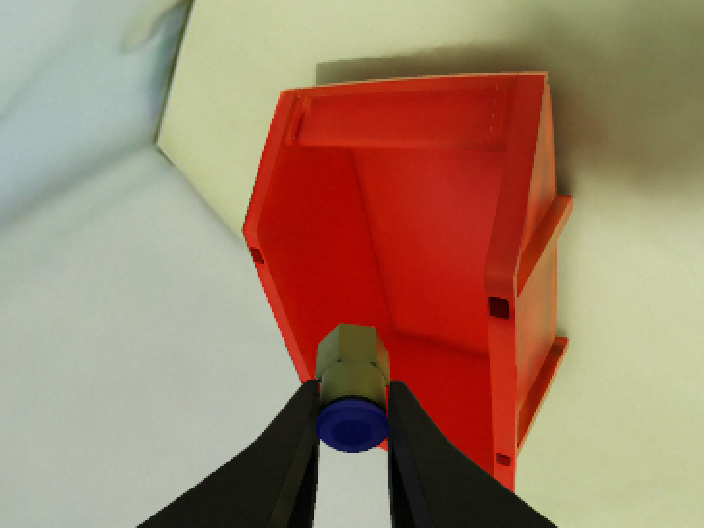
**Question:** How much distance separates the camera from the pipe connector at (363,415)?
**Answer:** I'd say 96 millimetres.

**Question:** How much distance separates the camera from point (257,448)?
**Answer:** I'd say 74 millimetres.

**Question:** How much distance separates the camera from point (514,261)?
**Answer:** I'd say 123 millimetres.

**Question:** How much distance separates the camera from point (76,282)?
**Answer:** I'd say 270 millimetres.

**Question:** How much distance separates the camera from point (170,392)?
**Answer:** I'd say 266 millimetres.

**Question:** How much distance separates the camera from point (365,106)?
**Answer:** I'd say 165 millimetres.

